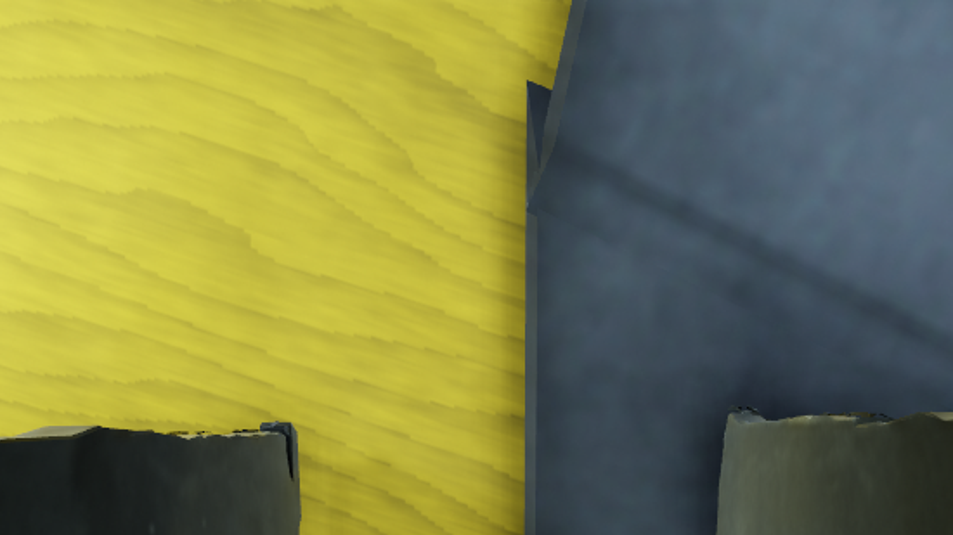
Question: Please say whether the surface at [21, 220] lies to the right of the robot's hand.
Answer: No.

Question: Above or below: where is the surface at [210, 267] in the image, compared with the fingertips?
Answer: Above.

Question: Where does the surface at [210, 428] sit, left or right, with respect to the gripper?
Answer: left

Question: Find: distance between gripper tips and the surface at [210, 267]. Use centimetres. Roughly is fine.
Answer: 4

